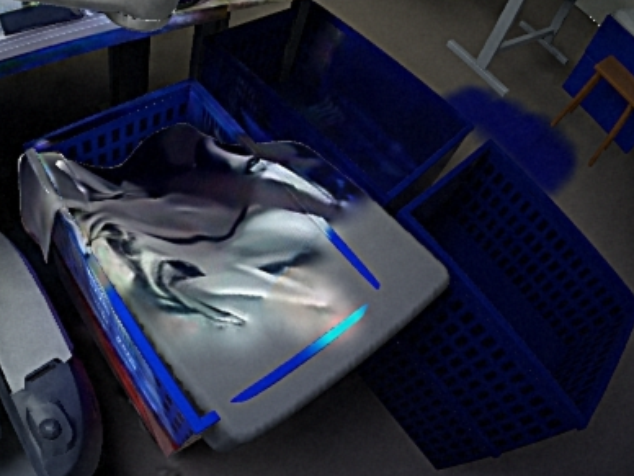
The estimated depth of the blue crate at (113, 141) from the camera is 94.9 cm.
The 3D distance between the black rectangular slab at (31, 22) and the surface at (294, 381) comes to 80.0 cm.
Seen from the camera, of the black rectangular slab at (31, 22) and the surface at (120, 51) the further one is the surface at (120, 51).
